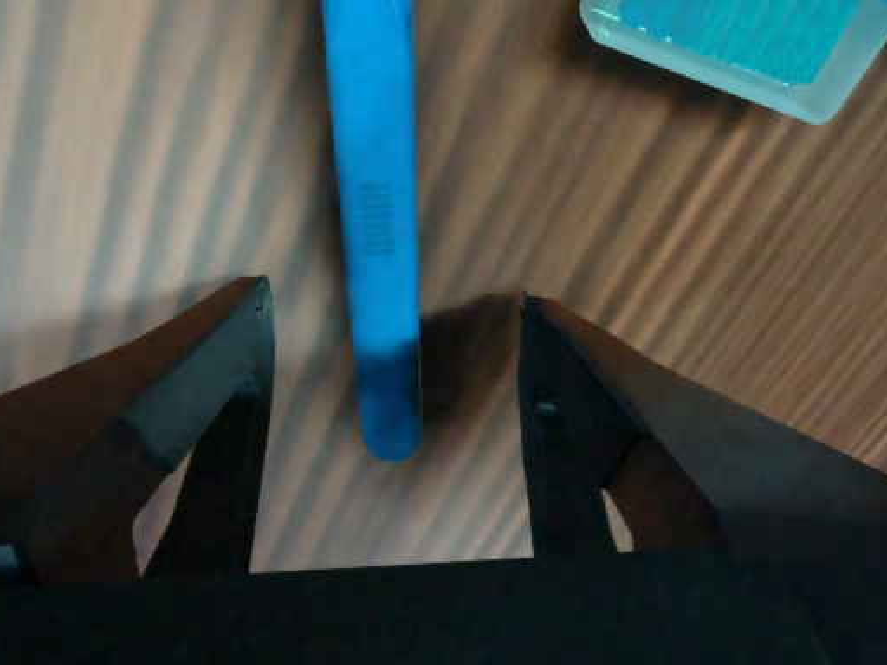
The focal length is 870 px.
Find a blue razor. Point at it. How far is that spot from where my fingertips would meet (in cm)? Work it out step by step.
Where the fingertips would meet: at (399, 334), depth ≈ 13.5 cm
Blue razor: at (385, 47), depth ≈ 10.3 cm
Forward = object depth - fingertip depth = 10.3 - 13.5 = -3.2 cm
Right of the fingertips ≈ 0.0 cm
Down from the fingertips ≈ -3.5 cm
Distance = √(forward² + right² + down²) = √((-3.2)² + 0.0² + (-3.5)²) = 4.7 cm
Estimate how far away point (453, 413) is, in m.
0.155
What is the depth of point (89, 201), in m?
0.134
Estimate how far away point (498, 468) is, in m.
0.162
